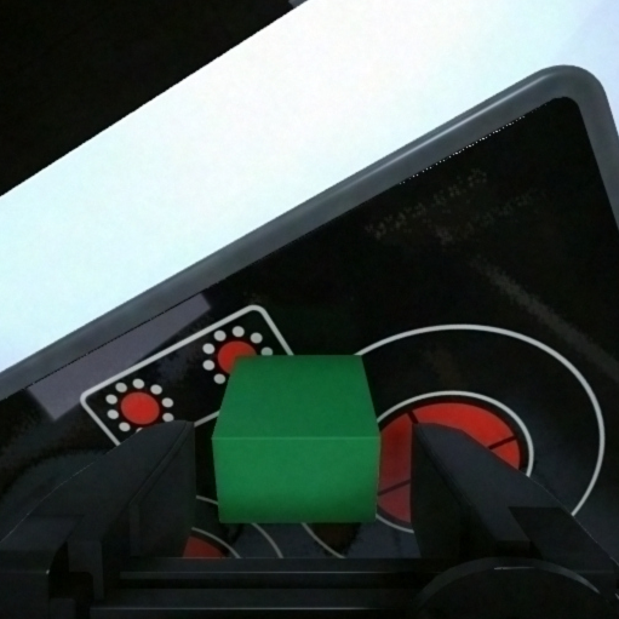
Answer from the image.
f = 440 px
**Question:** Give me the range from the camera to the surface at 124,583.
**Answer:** Approx. 0.071 m.

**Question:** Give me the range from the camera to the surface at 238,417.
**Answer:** Approx. 0.108 m.

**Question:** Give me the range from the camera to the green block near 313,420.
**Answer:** Approx. 0.107 m.

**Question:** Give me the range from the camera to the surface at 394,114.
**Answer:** Approx. 0.112 m.

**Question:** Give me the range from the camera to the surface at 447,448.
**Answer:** Approx. 0.094 m.

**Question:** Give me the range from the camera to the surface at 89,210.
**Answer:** Approx. 0.121 m.

